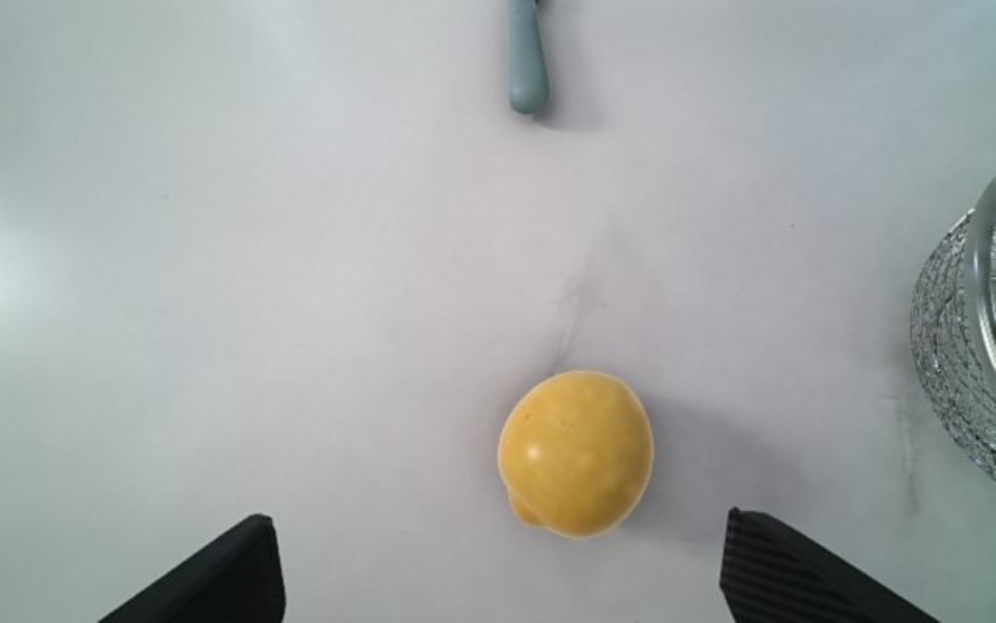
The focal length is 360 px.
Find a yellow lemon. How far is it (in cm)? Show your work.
Pixel: (557, 472)
Edge pixels: (551, 530), (601, 373)
Apparent size = sqrt((601 - 551)**2 + (530 - 373)**2) = 165 px
Real size ~ 5.9 cm
Distance = focal length * real size / apparent size = 360 * 5.9 / 165 = 12.9 cm
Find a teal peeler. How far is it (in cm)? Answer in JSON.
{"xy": [531, 73], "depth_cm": 20.6}
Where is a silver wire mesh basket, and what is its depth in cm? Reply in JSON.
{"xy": [978, 265], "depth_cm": 13.4}
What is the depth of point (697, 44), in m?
0.24
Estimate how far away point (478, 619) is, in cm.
15.7
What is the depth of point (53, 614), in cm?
15.3
